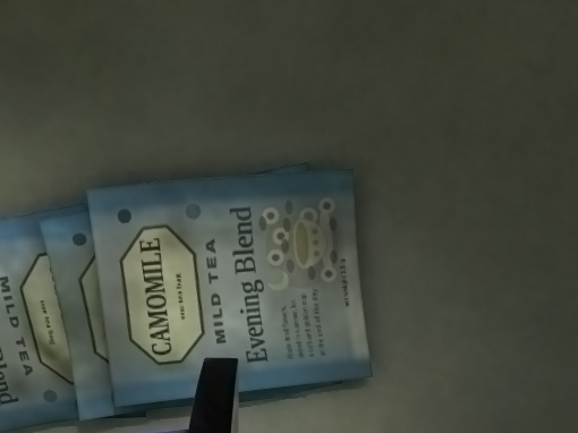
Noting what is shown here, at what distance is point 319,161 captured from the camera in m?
0.216

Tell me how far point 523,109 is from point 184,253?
4.06 inches

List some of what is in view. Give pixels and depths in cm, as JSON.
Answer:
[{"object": "light blue packet", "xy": [296, 324], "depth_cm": 21.9}]

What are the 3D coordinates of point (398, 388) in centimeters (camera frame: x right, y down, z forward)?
(3.4, 5.3, 23.1)

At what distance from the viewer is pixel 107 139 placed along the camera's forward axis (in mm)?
216

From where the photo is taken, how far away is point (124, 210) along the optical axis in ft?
0.700

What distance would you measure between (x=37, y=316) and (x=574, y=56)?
0.171 metres

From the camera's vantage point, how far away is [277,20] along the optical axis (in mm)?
208

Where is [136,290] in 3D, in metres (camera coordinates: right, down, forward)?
(-0.045, 0.022, 0.216)

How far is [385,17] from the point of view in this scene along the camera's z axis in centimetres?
20.8

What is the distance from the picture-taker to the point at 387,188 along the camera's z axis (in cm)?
21.8

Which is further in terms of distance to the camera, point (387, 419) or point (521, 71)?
point (387, 419)

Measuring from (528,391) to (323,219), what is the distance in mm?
84

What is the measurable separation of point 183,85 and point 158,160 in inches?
0.89

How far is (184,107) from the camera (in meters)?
0.214

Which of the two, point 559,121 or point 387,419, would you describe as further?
point 387,419

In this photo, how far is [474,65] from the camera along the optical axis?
0.689 ft
